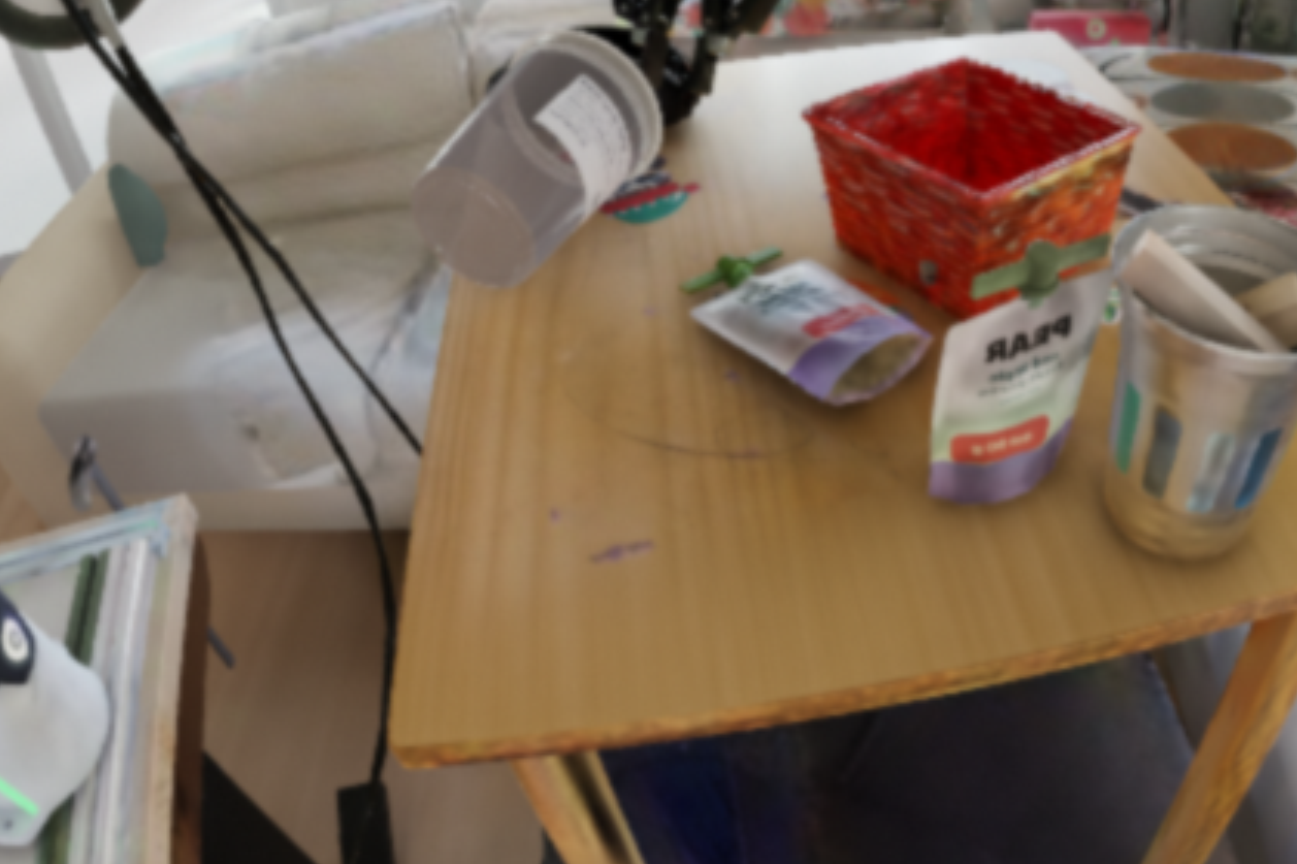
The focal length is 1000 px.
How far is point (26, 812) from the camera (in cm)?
55.1
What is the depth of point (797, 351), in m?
0.481
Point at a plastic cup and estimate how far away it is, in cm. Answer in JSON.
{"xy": [521, 212], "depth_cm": 53.2}
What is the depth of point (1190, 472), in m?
0.349
